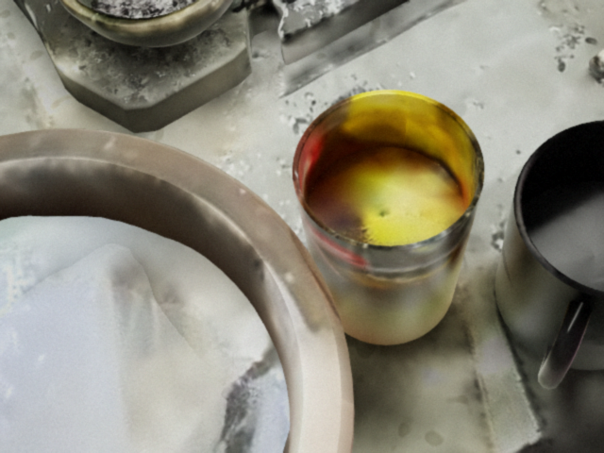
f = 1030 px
Input: Please give distance of the spot at pixel (420, 271) from the ceramic bowl at pixel (190, 21).
A. 6.5 inches
B. 1.7 inches
C. 3.3 inches
Output: A
Input: how far is it the spot at pixel (111, 247) to the spot at pixel (534, 159)
A. 6.9 inches
B. 11.1 inches
Output: A
Input: How much distance separates the camera from the ceramic bowl at pixel (190, 21)?
A. 18.5 inches
B. 11.9 inches
Output: A
Input: Depth of the spot at pixel (534, 159) from the viewer?
A. 16.3 inches
B. 30.2 inches
Output: A
Input: Could you estimate how far the spot at pixel (420, 271) is from the camera?
A. 27.9 inches
B. 15.7 inches
Output: B
